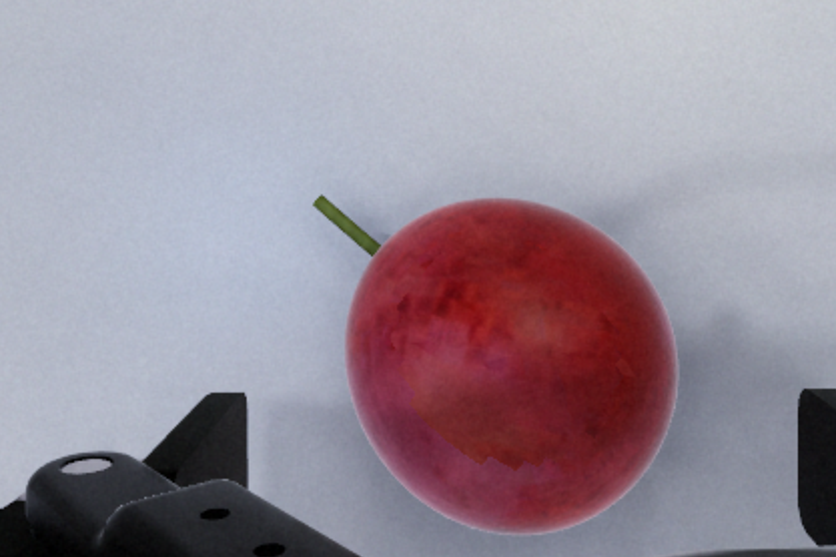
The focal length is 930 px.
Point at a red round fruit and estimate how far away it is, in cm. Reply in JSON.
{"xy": [520, 353], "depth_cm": 15.1}
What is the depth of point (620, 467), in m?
0.157
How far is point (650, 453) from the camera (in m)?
0.163
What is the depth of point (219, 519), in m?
0.076
